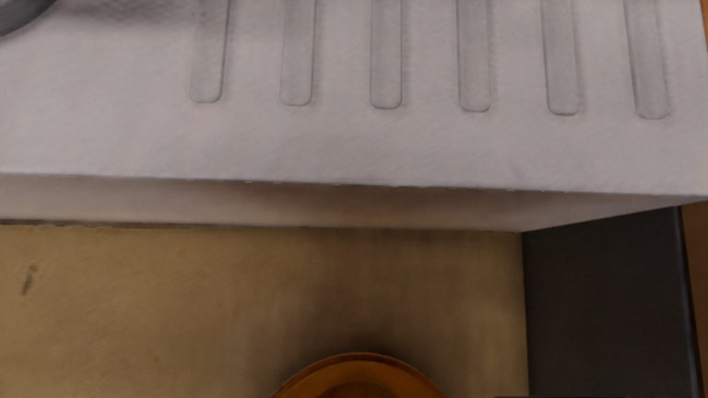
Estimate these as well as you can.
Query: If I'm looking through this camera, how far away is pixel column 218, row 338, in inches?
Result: 6.2 inches.
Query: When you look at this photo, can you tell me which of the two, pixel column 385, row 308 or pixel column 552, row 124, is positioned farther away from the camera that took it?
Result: Pixel column 385, row 308.
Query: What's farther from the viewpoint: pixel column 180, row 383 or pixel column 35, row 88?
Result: Pixel column 180, row 383.
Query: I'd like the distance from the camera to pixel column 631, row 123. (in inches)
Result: 3.0 inches.
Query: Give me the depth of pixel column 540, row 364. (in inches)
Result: 5.7 inches.
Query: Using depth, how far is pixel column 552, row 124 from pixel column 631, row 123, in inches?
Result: 0.6 inches.
